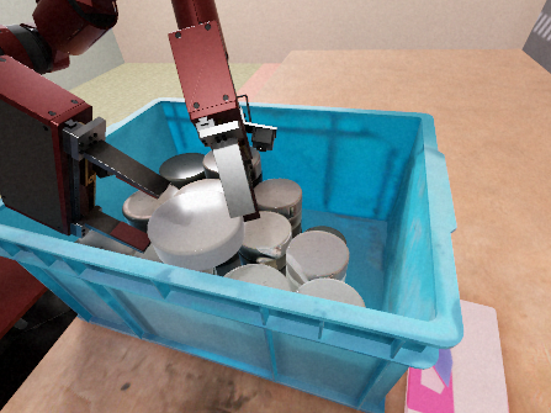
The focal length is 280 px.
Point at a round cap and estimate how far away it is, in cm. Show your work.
Pixel: (306, 257)
Edge pixels: (286, 259), (348, 253)
Span in pixels = √((348 − 286)² + (259 − 253)²) = 62 px
Actual span ≈ 9.4 cm
Depth = focal length × actual span / span in pixels = 280 × 9.4 / 62 = 42.5 cm
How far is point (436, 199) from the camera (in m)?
0.319
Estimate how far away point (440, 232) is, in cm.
28.3
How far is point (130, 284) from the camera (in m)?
0.322
